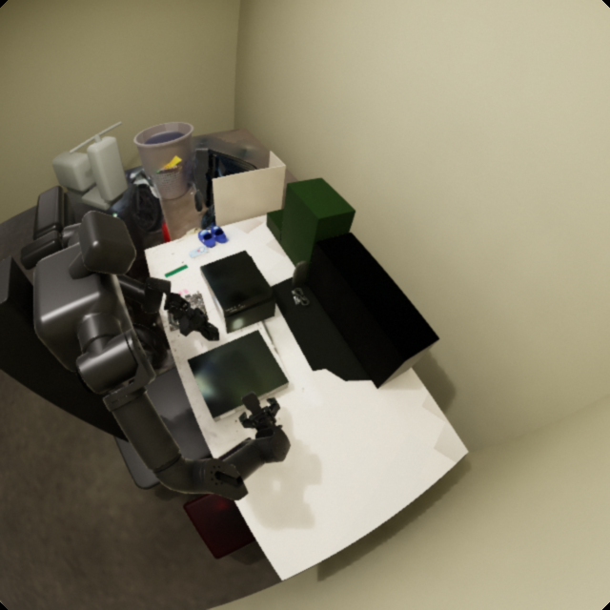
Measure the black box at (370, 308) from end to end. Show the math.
Physical size ≈ 65.9 cm
Edges: (324, 239), (410, 367)
Size in pixels = sqrt((410 - 324)^2 + (367 - 239)^2) = 154 px
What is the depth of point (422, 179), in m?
1.468
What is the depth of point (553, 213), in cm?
88.3
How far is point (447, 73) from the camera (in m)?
1.009
